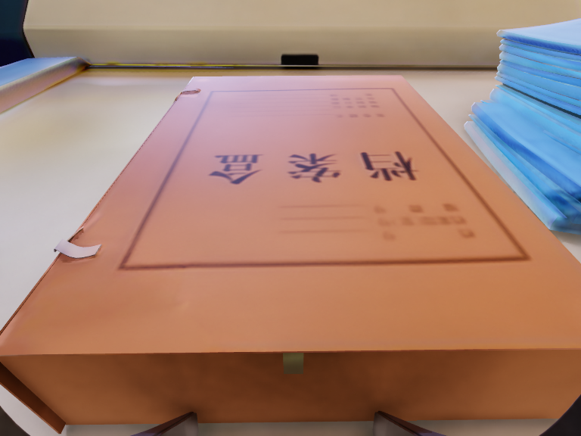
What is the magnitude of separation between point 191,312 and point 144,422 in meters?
0.067

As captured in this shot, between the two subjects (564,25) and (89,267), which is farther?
(564,25)

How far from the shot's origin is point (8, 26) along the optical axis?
615 millimetres

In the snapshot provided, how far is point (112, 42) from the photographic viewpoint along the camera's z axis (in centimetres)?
61.1

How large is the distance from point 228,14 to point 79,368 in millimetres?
644

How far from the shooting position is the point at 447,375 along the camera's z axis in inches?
4.79

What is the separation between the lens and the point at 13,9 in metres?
0.622

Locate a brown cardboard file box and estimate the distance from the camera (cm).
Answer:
(342, 275), 13.2 cm

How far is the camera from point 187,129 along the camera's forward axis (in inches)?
9.59

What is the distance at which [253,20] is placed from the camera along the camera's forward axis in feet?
1.969

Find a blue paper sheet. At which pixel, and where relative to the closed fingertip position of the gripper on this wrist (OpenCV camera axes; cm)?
[558, 116], offset (25.4, -18.1, 17.4)

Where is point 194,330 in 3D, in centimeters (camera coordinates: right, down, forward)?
(-3.2, 3.8, 11.3)

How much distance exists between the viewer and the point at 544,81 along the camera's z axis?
1.082 feet

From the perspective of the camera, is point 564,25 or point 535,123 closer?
point 535,123

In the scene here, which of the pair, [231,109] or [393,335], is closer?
[393,335]

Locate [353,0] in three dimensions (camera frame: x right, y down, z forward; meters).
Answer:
(0.114, -0.394, 0.605)

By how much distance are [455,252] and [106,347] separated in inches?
5.37

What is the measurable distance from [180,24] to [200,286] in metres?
0.624

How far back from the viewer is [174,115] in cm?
26.4
